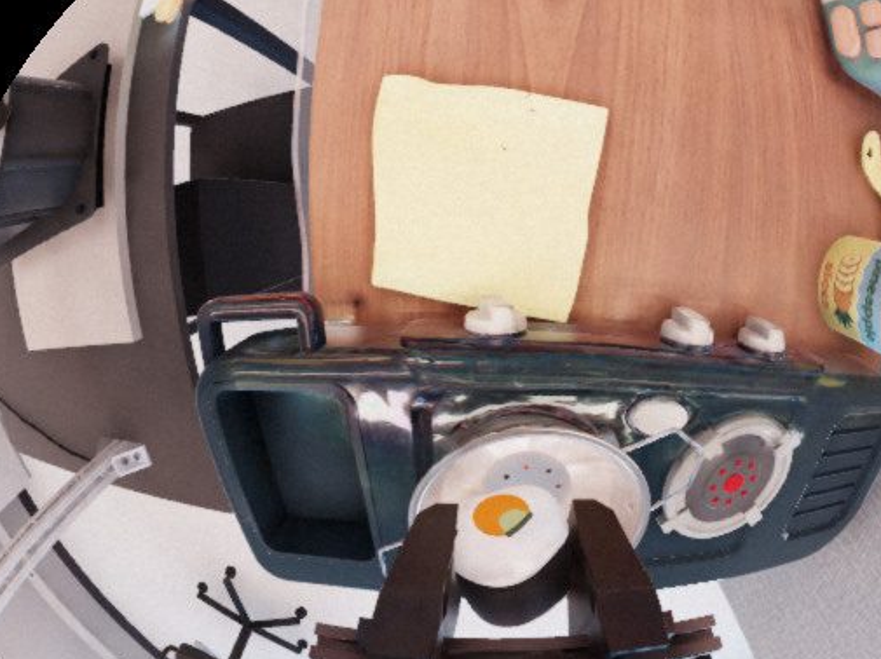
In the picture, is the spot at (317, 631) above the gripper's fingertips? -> No.
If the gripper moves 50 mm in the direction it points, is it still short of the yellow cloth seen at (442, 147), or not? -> Yes.
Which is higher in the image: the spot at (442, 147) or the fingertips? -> The spot at (442, 147).
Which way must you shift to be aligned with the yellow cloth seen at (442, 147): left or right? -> left
